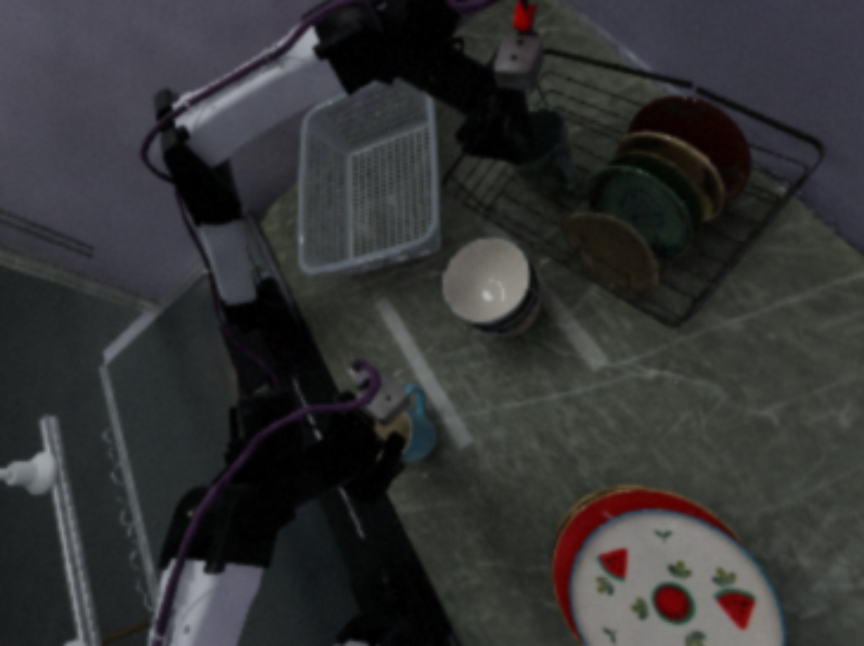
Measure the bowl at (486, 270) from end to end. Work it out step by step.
Physical size ≈ 12.0 cm
Opposite edges: (443, 281), (529, 281)
Size in pixels = 529 - 443 = 86 px
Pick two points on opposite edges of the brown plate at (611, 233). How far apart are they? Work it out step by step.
Physical size ≈ 14.3 cm
Opposite edges: (561, 225), (657, 273)
Size in pixels = √((657 - 561)² + (273 - 225)²) = 107 px
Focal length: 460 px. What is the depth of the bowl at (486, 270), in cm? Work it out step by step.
Distance = focal length × physical size / size in pixels = 460 × 12.0 / 86 = 64.2 cm
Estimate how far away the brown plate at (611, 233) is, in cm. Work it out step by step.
Distance = focal length × physical size / size in pixels = 460 × 14.3 / 107 = 61.5 cm
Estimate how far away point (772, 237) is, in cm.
60.2
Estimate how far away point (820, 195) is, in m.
0.584
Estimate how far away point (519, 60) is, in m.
0.465
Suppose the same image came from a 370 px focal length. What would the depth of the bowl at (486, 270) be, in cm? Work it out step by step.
Distance = focal length × physical size / size in pixels = 370 × 12.0 / 86 = 51.6 cm
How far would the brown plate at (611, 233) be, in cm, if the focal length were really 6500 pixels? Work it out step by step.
Distance = focal length × physical size / size in pixels = 6500 × 14.3 / 107 = 868.7 cm
